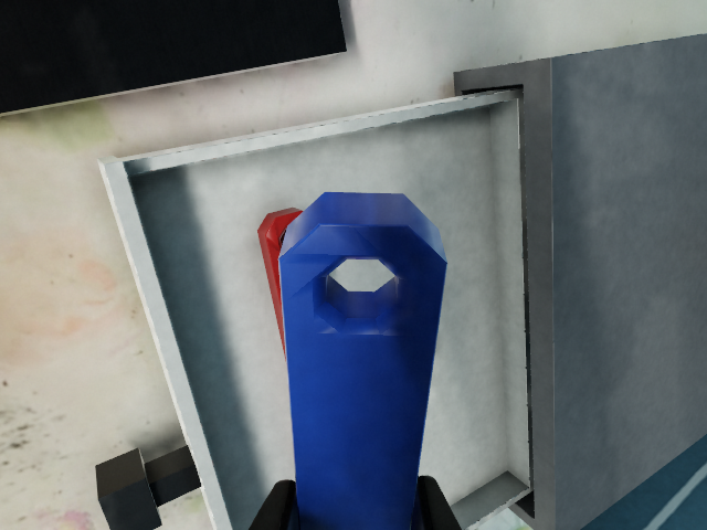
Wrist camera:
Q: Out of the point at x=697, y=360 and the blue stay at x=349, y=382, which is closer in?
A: the blue stay at x=349, y=382
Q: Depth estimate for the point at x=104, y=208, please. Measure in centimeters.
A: about 16.2 cm
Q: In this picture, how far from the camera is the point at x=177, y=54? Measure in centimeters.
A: about 14.5 cm
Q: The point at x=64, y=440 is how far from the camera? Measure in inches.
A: about 6.8 in
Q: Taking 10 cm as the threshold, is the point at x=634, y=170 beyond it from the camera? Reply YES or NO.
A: YES
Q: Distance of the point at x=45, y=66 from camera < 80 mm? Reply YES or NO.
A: NO
